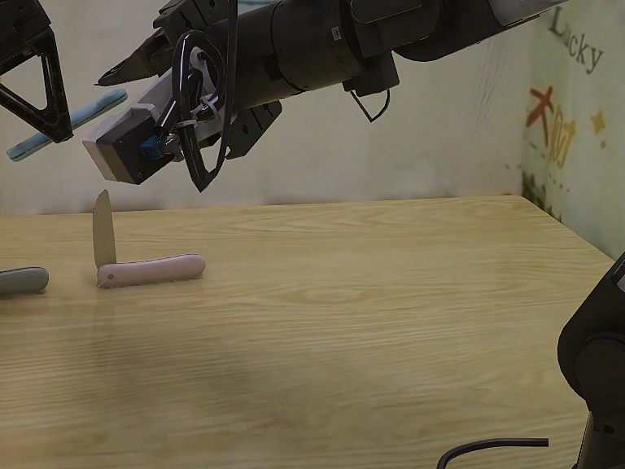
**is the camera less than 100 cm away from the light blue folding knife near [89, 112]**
yes

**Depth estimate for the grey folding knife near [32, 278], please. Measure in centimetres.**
roughly 83 cm

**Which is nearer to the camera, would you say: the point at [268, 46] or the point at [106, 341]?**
the point at [268, 46]

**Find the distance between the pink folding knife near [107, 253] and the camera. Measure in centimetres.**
roughly 85 cm

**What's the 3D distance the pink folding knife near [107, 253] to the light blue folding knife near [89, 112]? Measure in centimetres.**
roughly 16 cm

